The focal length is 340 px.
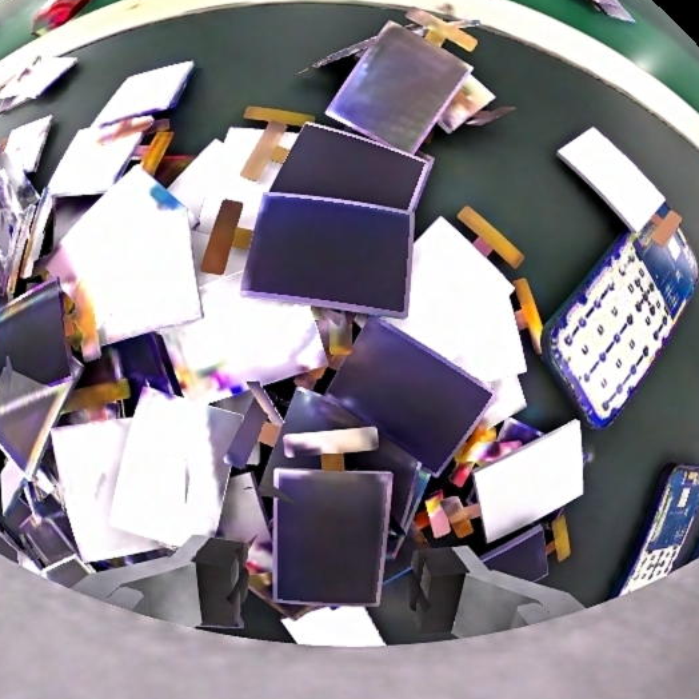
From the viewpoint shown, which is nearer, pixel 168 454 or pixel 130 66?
pixel 168 454

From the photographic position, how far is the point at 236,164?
0.10 metres

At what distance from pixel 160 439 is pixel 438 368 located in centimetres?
8.6

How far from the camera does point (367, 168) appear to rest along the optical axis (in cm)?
10.5

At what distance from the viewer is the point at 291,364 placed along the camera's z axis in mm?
99

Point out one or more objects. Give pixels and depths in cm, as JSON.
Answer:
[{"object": "loose screen", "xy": [335, 551], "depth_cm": 8.9}, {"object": "circuit board", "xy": [612, 320], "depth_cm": 10.5}]

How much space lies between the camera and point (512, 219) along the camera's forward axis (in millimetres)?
114

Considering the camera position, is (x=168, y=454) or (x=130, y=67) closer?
(x=168, y=454)

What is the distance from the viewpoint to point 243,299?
95mm

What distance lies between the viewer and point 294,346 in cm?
9.8

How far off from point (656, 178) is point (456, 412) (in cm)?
17.4

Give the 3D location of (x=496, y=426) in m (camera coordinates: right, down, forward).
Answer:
(0.053, 0.026, 0.113)

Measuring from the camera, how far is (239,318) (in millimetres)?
96

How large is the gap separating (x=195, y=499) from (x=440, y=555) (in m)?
0.07

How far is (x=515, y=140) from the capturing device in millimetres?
114

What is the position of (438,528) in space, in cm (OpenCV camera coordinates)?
(3.3, 6.4, 11.1)

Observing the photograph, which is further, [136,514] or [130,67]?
[130,67]

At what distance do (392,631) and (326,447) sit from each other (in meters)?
0.10
